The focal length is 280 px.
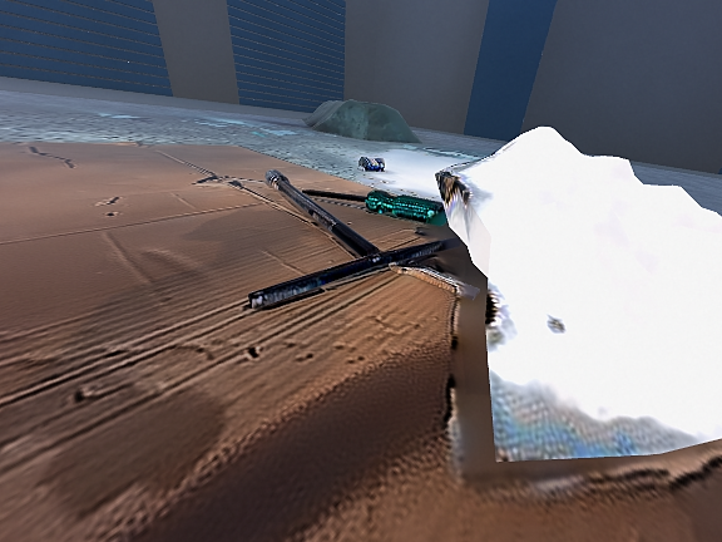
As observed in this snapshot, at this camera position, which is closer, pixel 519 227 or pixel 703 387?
pixel 703 387

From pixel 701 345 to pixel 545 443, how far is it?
9.5cm

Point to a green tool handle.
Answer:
[401, 205]

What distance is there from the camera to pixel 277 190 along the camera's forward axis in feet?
1.347

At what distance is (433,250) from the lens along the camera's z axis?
0.801 feet

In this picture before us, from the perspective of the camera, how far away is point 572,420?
75 mm

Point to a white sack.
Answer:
[705, 329]

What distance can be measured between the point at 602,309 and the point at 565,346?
0.108 ft

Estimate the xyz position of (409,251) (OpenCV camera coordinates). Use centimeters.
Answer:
(4.3, -1.7, 23.3)

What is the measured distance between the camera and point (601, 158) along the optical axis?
0.207 metres

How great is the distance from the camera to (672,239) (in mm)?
135

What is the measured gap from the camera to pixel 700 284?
0.117 meters

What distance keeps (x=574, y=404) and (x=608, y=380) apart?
0.020 metres

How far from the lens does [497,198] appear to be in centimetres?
16.6

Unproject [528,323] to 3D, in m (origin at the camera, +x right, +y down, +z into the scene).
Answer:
(0.061, 0.018, 0.093)

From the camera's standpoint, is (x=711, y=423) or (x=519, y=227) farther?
(x=519, y=227)

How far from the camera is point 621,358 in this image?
9.0cm

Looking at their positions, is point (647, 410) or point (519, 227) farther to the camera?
point (519, 227)

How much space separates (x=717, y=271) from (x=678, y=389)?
0.091 metres
